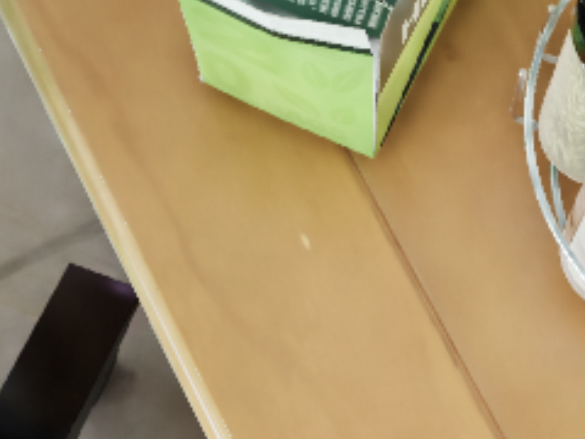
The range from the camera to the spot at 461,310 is 519 millimetres.
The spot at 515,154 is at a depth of 537 millimetres.
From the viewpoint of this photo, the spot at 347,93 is 491 millimetres away.
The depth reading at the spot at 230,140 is 542 millimetres.
